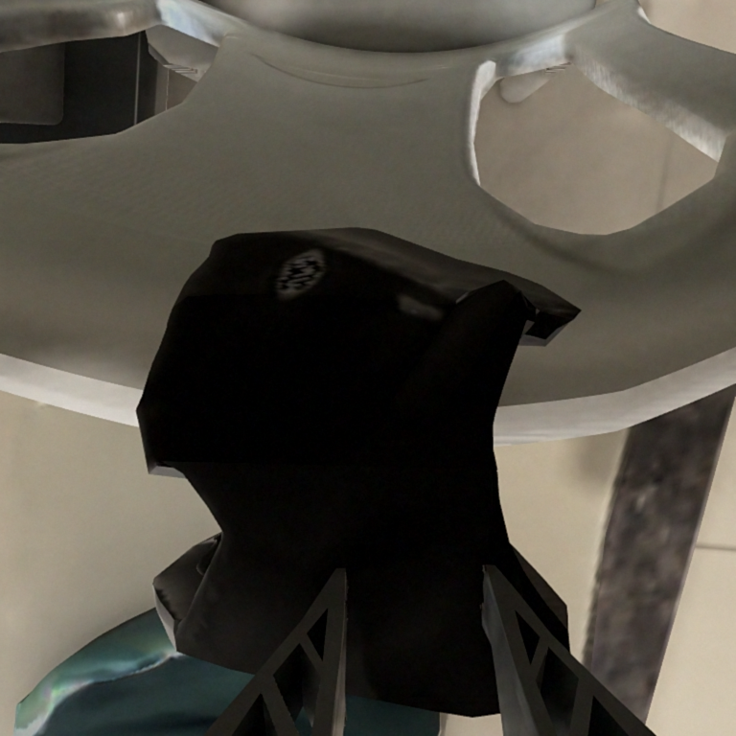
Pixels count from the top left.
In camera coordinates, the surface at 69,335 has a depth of 21.3 cm.
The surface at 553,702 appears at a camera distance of 10.1 cm.
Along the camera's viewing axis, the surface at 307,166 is 37.0 cm out.
